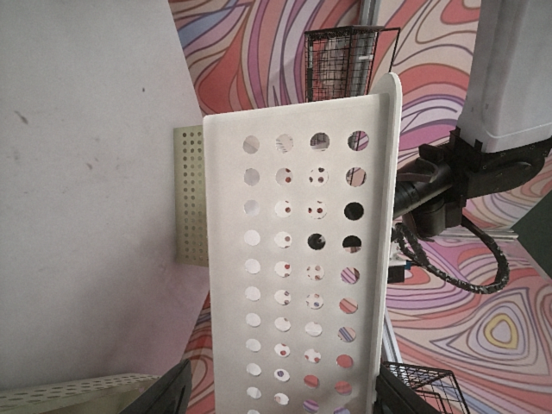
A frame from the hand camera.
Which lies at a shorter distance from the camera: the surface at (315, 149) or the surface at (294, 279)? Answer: The surface at (294, 279)
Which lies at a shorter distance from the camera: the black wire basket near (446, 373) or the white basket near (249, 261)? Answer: The white basket
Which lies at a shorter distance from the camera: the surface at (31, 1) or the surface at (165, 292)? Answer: The surface at (31, 1)
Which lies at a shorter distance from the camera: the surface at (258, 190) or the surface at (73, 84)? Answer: The surface at (258, 190)
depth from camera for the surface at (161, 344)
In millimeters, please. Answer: 354 mm
